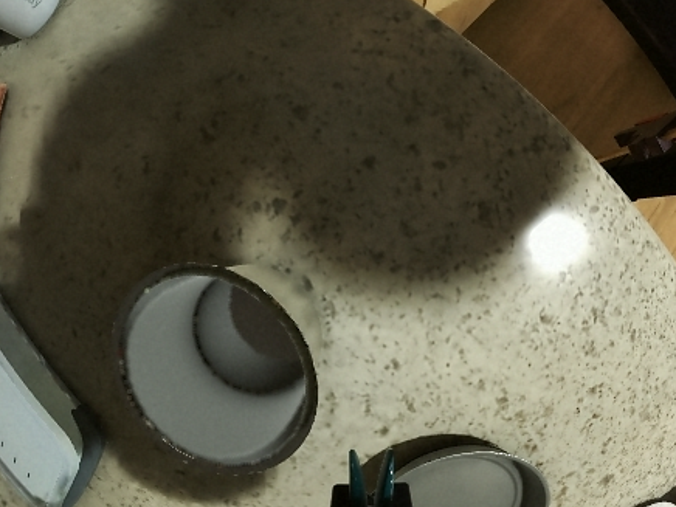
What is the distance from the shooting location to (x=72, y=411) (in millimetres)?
244

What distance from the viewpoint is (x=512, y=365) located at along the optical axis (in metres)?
0.219

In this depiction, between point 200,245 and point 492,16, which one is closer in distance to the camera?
point 200,245

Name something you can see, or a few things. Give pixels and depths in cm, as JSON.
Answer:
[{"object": "cup", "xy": [206, 375], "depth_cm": 22.5}]

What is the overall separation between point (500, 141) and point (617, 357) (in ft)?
0.581

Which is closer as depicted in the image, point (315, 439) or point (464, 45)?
point (464, 45)

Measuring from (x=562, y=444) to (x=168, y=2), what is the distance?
44.4 centimetres

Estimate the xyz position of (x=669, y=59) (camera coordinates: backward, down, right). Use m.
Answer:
(-0.197, -0.163, 0.276)

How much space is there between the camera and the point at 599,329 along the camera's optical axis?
211 mm

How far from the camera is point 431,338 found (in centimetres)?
22.2

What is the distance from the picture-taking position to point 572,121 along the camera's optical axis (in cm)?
99.9

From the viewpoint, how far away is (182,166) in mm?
229

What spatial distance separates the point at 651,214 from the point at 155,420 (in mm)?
1464

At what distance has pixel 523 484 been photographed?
21.7cm

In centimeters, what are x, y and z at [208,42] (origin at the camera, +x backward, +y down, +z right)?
(-22.2, -14.4, -9.2)

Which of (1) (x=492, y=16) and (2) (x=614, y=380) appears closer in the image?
(2) (x=614, y=380)

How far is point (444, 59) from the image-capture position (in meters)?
0.209

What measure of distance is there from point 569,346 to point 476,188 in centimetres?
12.5
